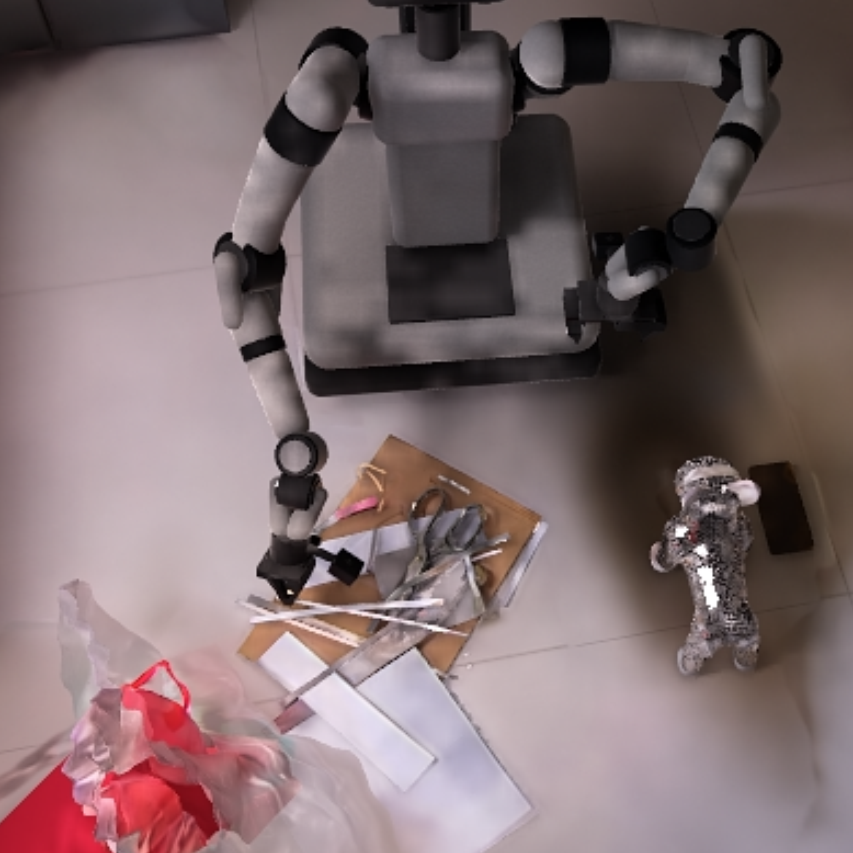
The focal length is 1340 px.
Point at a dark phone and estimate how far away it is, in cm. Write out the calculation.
Position in the image: (792, 527)
Endpoints: (768, 462), (793, 552)
Size in the image = √((793 - 768)² + (552 - 462)²) = 93 px
Physical size ≈ 15.9 cm
Depth = focal length × physical size / size in the image = 1340 × 15.9 / 93 = 229.1 cm
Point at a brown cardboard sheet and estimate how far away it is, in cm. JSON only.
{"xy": [408, 474], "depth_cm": 218.0}
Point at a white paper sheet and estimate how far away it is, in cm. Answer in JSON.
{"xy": [470, 823], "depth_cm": 191.4}
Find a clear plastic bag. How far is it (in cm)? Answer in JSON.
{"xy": [332, 832], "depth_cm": 182.1}
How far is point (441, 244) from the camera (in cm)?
215.6
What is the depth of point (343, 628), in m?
2.04
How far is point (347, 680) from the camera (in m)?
2.00
